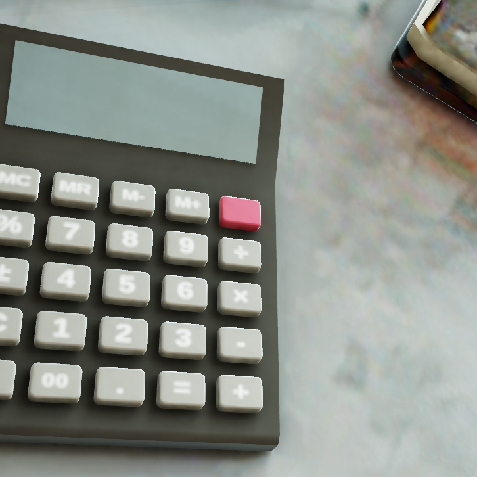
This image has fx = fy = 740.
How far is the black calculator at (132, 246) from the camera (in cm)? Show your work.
Actual span ≈ 14.7 cm
Opposite edges: (101, 445), (162, 55)
Apparent span = √((162 − 101)² + (445 − 55)²) = 395 px
Distance from the camera = focal length × actual span ÷ apparent span = 740 × 14.7 ÷ 395 = 27.5 cm
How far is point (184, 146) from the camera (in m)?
0.29
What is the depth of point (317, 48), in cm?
37.8
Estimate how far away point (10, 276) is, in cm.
24.6
